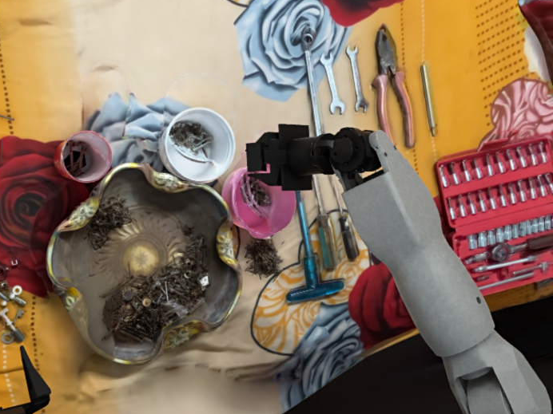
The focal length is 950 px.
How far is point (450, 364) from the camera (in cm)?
136.6
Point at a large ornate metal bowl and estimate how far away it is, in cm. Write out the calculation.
Pixel: (81, 276)
Edge pixels: (61, 299), (230, 216)
Size in the image = √((230 - 61)² + (299 - 216)²) = 188 px
Actual size ≈ 29.8 cm
Distance = focal length · actual size / size in the image = 950 · 29.8 / 188 = 150.6 cm
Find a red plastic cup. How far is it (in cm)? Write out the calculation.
Pixel: (100, 155)
Edge pixels: (66, 140), (103, 176)
Size in the image = √((103 - 66)² + (176 - 140)²) = 52 px
Actual size ≈ 7.6 cm
Distance = focal length · actual size / size in the image = 950 · 7.6 / 52 = 138.8 cm
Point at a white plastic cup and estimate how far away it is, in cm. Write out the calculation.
Pixel: (223, 132)
Edge pixels: (169, 124), (228, 167)
Size in the image = √((228 - 169)² + (167 - 124)²) = 73 px
Actual size ≈ 11.7 cm
Distance = focal length · actual size / size in the image = 950 · 11.7 / 73 = 152.3 cm
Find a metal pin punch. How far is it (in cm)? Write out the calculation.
Pixel: (428, 103)
Edge pixels: (422, 64), (433, 137)
Size in the image = √((433 - 422)² + (137 - 64)²) = 74 px
Actual size ≈ 13.1 cm
Distance = focal length · actual size / size in the image = 950 · 13.1 / 74 = 168.2 cm
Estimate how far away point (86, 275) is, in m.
1.50
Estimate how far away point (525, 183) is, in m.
1.76
